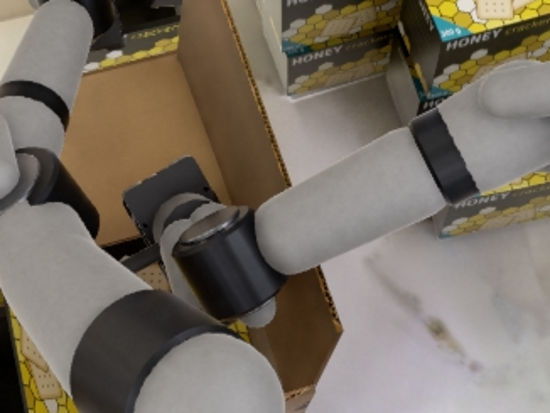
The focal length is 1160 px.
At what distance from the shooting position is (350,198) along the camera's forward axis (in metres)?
0.743

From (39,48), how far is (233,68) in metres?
0.159

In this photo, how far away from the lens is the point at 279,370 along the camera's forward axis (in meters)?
0.977

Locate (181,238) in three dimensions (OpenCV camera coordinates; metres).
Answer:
(-0.063, 0.021, 0.778)

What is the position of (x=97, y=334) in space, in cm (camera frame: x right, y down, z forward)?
(-9.8, 7.0, 63.8)

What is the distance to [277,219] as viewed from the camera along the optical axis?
0.756 metres

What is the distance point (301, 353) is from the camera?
35.34 inches

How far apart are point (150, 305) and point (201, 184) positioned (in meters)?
0.298

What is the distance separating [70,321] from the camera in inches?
26.12

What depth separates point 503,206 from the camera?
125.9 cm

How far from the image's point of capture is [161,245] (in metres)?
0.873

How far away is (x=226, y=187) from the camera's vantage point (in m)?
1.028

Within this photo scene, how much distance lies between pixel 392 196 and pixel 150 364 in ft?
0.696

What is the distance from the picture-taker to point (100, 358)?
628mm

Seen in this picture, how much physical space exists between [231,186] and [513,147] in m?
0.342

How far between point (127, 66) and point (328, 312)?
0.412m

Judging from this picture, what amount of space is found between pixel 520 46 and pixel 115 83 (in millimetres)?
429

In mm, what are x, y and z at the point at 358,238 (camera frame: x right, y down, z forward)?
(55, 21, 755)
